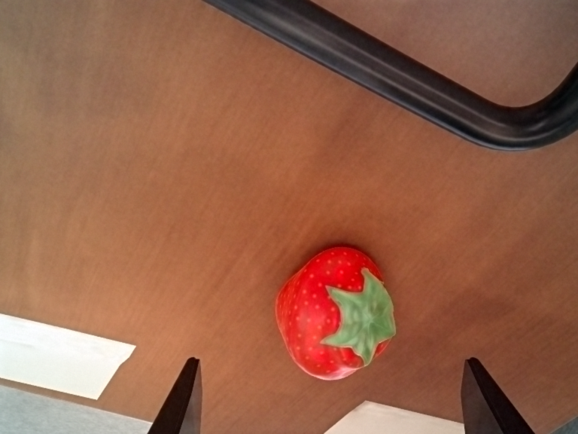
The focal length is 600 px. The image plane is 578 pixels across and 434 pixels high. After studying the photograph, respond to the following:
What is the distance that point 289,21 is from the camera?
4.04 inches

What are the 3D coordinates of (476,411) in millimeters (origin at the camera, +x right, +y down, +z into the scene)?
(44, 45, 139)

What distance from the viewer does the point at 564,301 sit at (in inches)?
8.70

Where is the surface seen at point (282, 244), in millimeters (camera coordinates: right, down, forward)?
(-2, 9, 204)

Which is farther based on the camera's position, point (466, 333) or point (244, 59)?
point (466, 333)

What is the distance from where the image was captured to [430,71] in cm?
11.3

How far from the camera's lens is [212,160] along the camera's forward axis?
18.0 centimetres

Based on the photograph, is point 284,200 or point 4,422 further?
point 4,422

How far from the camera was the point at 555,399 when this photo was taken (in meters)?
0.266

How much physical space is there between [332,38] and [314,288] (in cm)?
9.3

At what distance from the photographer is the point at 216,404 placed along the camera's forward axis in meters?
0.274

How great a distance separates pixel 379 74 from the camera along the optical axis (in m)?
0.109

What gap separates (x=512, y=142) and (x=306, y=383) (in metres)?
0.171

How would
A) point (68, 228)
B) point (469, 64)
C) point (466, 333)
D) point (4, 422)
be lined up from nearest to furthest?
point (469, 64), point (68, 228), point (466, 333), point (4, 422)

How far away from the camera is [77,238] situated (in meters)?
0.203

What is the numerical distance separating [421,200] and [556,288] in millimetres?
69
